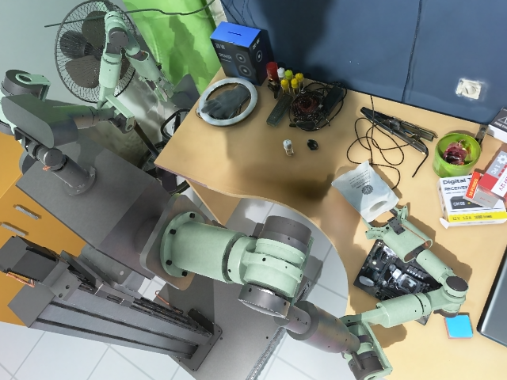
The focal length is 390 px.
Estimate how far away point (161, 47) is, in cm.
201.3
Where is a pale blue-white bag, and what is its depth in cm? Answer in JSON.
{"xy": [375, 201], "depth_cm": 118.0}
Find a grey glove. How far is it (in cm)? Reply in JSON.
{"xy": [233, 98], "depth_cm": 159.8}
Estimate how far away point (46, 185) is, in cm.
77.8
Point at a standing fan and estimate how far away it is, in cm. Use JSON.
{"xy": [88, 60], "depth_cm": 155.5}
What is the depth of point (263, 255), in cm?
62.1
